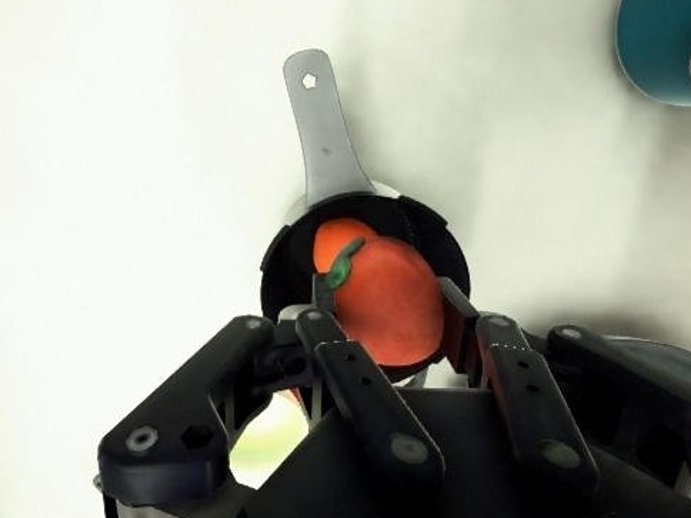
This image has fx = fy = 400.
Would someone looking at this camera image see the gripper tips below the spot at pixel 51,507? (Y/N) N
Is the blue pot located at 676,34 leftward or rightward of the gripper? right
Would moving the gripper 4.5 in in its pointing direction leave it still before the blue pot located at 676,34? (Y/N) N
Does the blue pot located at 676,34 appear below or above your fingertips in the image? above
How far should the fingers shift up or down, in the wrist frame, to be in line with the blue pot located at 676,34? 4 in up
